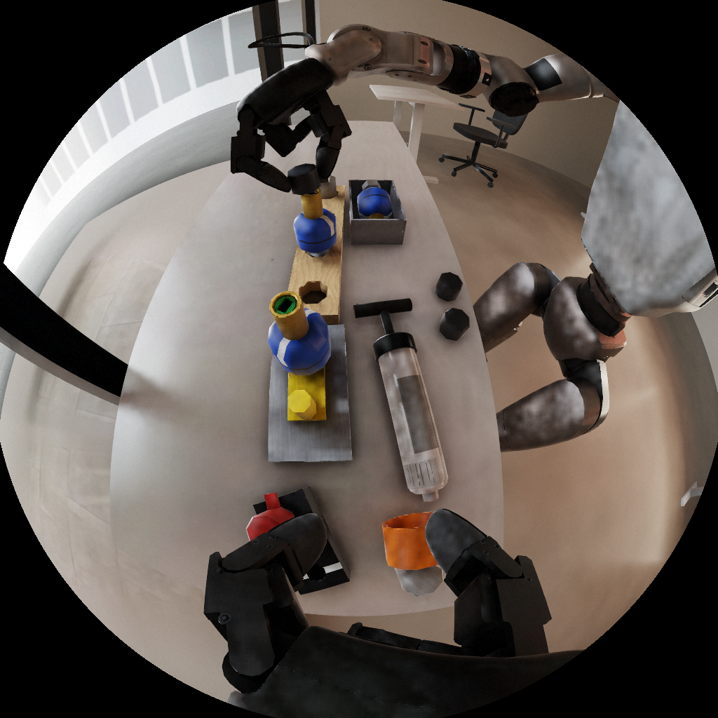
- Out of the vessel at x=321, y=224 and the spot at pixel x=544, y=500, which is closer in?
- The vessel at x=321, y=224
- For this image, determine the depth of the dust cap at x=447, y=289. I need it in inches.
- 10.4 inches
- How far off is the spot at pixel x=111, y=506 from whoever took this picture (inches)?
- 6.5 inches
